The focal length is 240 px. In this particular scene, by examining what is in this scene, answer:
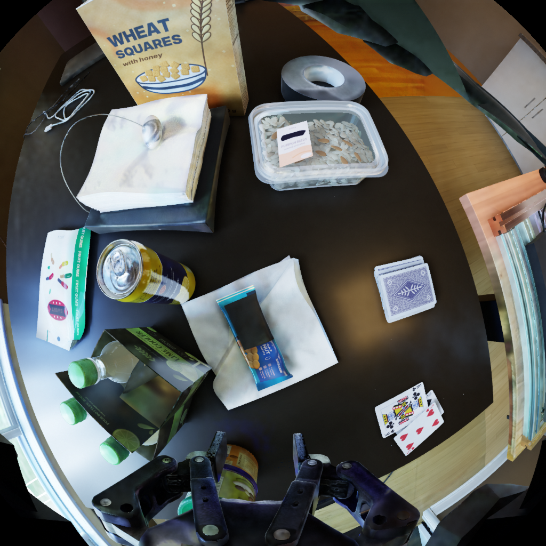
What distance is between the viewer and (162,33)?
179mm

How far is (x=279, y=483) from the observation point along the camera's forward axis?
0.920 ft

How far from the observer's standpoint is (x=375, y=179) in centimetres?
34.6

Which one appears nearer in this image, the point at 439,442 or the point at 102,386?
the point at 102,386

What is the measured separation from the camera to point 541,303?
283mm

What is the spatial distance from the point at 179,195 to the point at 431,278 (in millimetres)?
367

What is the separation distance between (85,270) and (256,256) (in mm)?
291

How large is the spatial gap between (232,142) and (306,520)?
1.449 feet

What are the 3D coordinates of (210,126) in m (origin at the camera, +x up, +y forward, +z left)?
(0.231, 0.324, 0.099)

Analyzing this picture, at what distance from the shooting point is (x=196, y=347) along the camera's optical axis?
0.313 metres

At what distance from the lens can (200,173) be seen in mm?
316

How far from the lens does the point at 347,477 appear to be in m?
0.087

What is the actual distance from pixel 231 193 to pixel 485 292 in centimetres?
150.5

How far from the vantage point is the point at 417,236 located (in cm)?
33.3

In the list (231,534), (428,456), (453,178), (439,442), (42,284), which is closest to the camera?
(231,534)

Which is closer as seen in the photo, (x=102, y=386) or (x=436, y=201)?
(x=102, y=386)

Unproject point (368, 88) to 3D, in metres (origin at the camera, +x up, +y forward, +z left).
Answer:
(0.391, 0.379, -0.202)
